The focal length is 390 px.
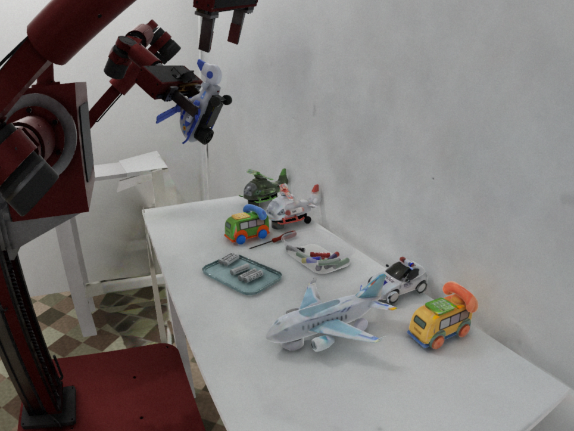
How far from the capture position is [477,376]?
555mm

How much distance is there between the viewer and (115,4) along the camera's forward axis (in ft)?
1.17

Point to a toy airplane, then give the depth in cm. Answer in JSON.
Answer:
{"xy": [311, 315], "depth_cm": 64.1}

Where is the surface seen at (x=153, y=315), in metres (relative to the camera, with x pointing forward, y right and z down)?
(2.132, -0.767, 0.584)

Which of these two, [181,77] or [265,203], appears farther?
[265,203]

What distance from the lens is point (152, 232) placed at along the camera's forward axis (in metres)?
1.11

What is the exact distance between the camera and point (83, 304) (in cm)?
183.0

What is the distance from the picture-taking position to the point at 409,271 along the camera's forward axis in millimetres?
780

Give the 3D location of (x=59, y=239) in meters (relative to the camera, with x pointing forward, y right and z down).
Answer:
(1.678, -1.094, 0.130)

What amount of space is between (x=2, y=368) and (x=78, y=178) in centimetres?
156.7

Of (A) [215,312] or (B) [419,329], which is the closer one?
(B) [419,329]

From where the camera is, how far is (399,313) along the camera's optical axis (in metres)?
0.74

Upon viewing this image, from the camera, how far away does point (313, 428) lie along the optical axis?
19.04 inches

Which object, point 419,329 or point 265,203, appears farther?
point 265,203

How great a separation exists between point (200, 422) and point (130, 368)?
0.37 meters

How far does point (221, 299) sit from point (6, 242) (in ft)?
1.76

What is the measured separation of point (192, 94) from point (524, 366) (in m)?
0.90

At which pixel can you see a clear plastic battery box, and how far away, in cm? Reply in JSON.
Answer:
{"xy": [334, 244], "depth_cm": 99.4}

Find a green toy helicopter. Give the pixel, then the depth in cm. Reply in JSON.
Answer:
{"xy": [258, 191], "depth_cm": 129.4}

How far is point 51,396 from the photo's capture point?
0.94 m
